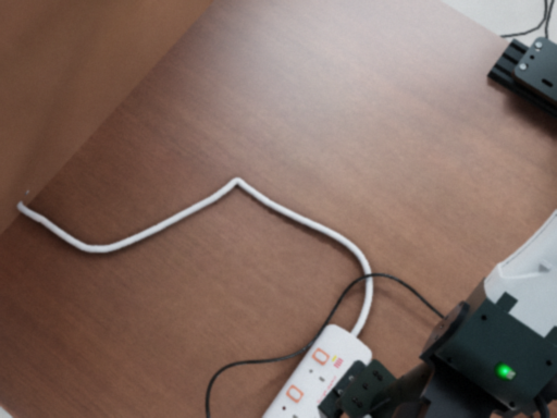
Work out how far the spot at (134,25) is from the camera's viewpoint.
Around 75.5 centimeters
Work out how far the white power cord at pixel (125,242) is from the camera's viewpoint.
Around 78.8 centimeters
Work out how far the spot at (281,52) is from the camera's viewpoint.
Around 85.7 centimeters
